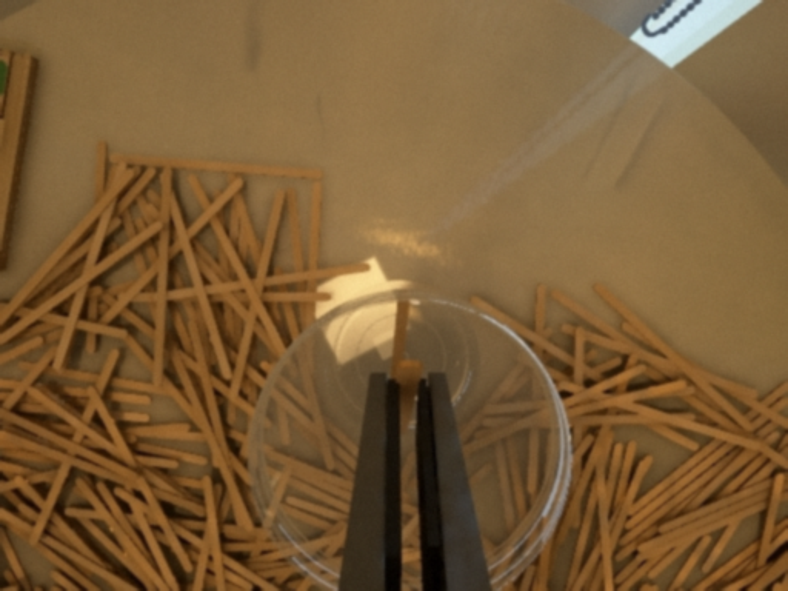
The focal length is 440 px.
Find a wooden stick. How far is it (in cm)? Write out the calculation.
Pixel: (741, 476)
Edge pixels: (716, 500), (764, 455)
Size in pixels = sqrt((764 - 716)**2 + (500 - 455)**2) = 66 px
Actual size ~ 4.4 cm
Depth = focal length * actual size / size in pixels = 440 * 4.4 / 66 = 29.3 cm
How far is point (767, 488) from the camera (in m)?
0.30
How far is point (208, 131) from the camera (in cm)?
28.6
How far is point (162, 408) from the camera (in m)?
0.30
